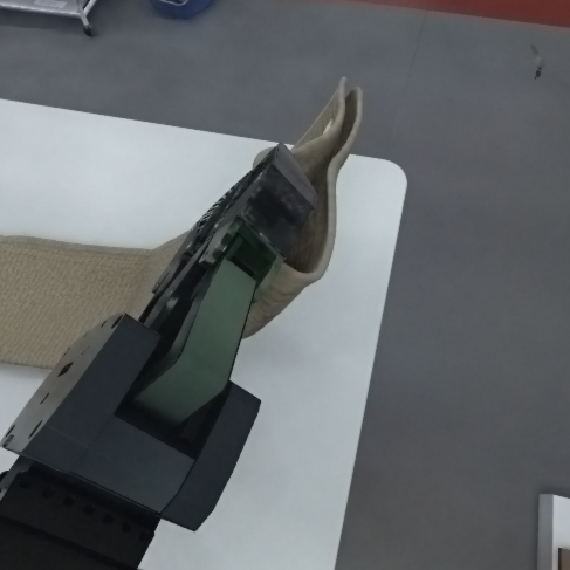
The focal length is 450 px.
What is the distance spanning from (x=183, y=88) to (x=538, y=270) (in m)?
1.496

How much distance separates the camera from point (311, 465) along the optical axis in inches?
18.84

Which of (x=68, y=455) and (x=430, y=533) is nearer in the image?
(x=68, y=455)

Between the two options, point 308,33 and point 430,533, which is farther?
point 308,33

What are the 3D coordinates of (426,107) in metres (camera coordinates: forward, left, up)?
(1.694, -0.541, 0.675)

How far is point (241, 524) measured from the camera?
463 millimetres

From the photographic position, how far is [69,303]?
58.0cm

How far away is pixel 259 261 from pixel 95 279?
46.8 centimetres

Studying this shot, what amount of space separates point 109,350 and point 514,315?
4.598ft

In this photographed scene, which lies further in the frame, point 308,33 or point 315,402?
point 308,33

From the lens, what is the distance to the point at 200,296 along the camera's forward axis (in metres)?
0.157

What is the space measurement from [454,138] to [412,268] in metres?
0.563

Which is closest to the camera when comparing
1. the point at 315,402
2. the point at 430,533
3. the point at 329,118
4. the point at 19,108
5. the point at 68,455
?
the point at 68,455

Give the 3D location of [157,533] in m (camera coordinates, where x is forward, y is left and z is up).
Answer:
(0.470, 0.130, -0.255)

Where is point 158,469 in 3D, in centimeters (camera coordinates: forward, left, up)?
(13.2, 3.6, -5.3)

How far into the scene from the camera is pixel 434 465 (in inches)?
46.02

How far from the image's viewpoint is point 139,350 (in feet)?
0.445

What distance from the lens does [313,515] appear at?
459 millimetres

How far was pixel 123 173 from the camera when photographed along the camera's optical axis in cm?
66.9

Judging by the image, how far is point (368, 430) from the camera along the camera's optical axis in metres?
1.226

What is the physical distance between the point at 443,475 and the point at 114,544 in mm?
1204

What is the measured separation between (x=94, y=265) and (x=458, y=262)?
1.139 m

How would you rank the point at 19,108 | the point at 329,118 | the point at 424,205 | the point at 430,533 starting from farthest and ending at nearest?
the point at 424,205
the point at 430,533
the point at 19,108
the point at 329,118
